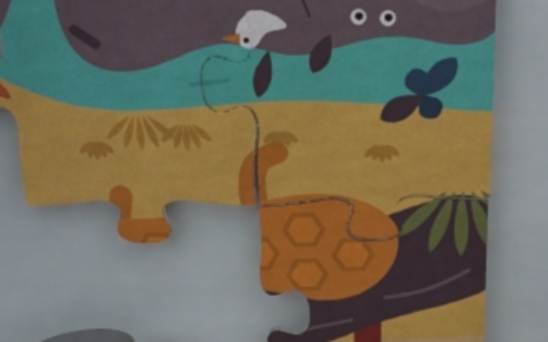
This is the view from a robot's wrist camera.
So how far away from us is the spot at pixel (78,168) in this picture in centimetres? Number only. 18.4
How far would I have to move to get from the spot at pixel (78,168) to the spot at pixel (545,24) in a straight line in centimetres? Number only. 10.6
For this image, determine the depth of the spot at pixel (377,125). Report lengths in centimetres. Number only. 17.3
I'd like the distance from the camera to the spot at pixel (376,93). Report lengths in centimetres. Number only. 17.0
Between the spot at pixel (131,234) and the spot at pixel (545,24), which is nearer the lens? spot at pixel (545,24)
Could you estimate how far the spot at pixel (442,101) is from the camera in centimetres? Number only. 16.9
